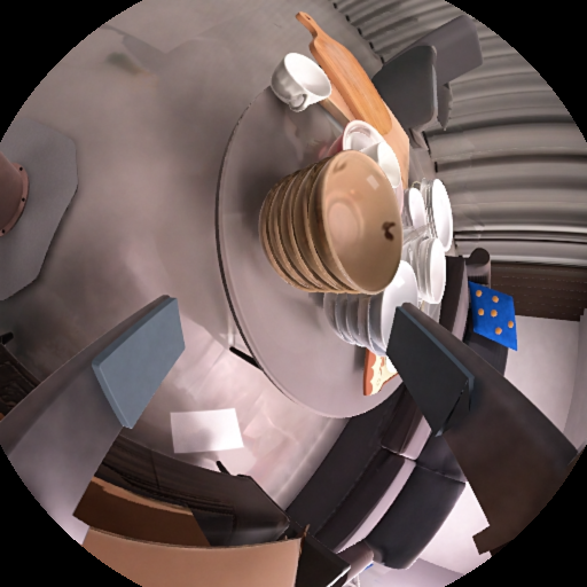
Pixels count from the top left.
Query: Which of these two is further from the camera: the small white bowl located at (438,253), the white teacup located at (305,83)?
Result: The small white bowl.
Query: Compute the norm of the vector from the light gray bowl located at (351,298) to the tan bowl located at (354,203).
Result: 105 millimetres.
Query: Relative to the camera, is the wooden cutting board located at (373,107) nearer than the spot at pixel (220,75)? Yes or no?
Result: Yes.
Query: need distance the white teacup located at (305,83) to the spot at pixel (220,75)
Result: 665 millimetres.
